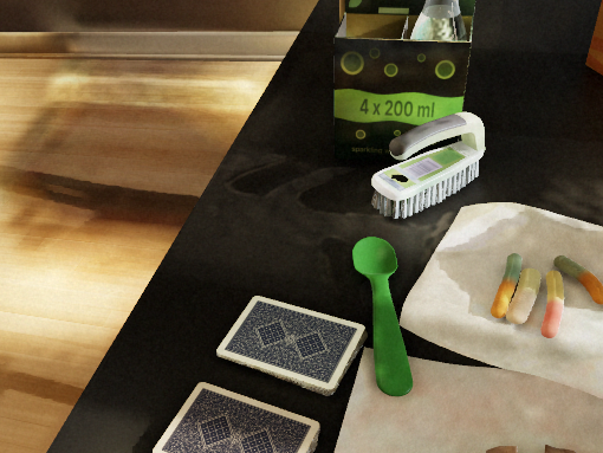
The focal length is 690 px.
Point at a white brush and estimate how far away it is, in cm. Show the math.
Position in the image: (415, 185)
Opposite edges: (374, 191), (484, 136)
Size in pixels = sqrt((484 - 374)^2 + (191 - 136)^2) = 123 px
Real size: about 10.4 cm
Distance = focal length * real size / size in pixels = 690 * 10.4 / 123 = 58.3 cm
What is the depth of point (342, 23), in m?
0.59
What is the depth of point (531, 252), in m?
0.52
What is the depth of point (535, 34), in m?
0.78
